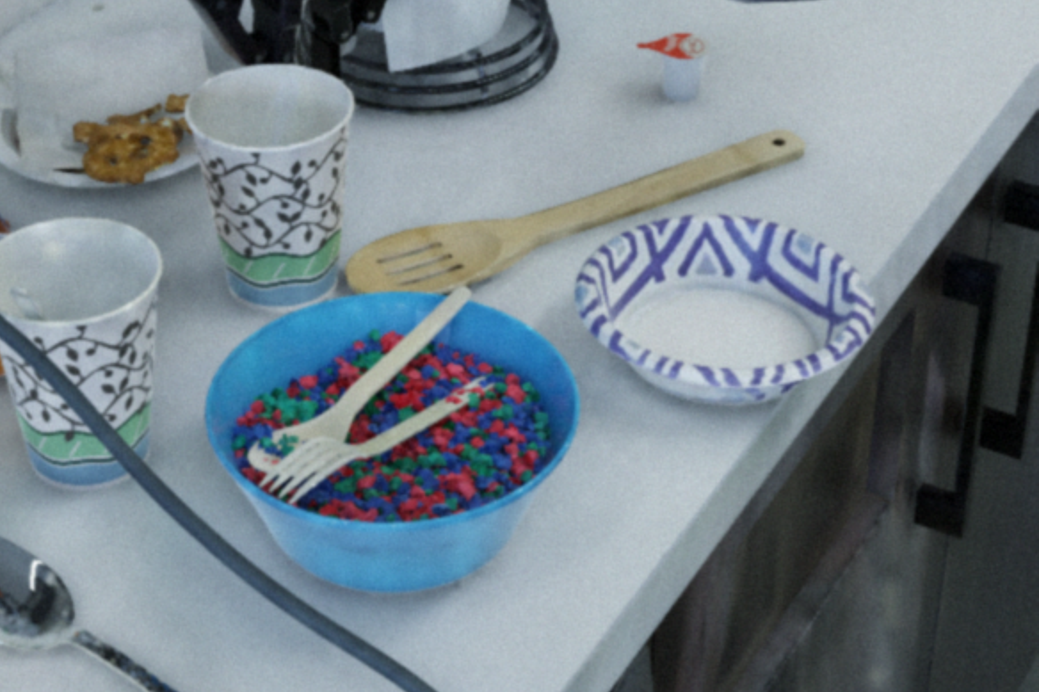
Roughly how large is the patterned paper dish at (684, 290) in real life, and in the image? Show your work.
Real size ≈ 15.0 cm
Opposite edges: (578, 310), (874, 310)
Size in pixels = 874 - 578 = 296 px
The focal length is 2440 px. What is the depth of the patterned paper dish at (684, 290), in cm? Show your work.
Distance = focal length * real size / size in pixels = 2440 * 15.0 / 296 = 123.6 cm
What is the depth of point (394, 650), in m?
1.10
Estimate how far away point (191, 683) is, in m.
1.08
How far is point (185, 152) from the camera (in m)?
1.42
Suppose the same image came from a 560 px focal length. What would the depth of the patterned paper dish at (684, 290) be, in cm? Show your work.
Distance = focal length * real size / size in pixels = 560 * 15.0 / 296 = 28.4 cm
